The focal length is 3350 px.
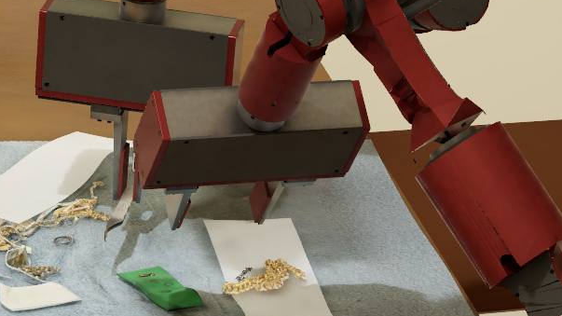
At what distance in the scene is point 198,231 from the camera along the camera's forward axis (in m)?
2.770

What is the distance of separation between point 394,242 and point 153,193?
0.708 feet

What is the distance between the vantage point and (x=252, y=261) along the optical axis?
2.712 metres

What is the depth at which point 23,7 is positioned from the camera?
10.717 feet

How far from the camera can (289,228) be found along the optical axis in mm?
2775

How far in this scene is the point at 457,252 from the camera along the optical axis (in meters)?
3.497

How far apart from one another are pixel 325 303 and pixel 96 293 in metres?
0.181

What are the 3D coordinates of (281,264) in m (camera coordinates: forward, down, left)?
(2.701, 0.086, -0.001)

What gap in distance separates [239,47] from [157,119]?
26.7cm

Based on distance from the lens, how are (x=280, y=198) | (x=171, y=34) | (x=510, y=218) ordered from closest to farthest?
1. (x=510, y=218)
2. (x=171, y=34)
3. (x=280, y=198)

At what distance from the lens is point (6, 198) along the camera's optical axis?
109.88 inches

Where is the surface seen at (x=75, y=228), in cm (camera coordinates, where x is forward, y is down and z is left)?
(275.5, 5.8, 16.9)

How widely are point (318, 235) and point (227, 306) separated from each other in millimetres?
178

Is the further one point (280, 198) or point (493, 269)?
point (280, 198)

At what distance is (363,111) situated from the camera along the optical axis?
247.4 cm

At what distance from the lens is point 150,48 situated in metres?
2.668

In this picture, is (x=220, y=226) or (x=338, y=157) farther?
(x=220, y=226)
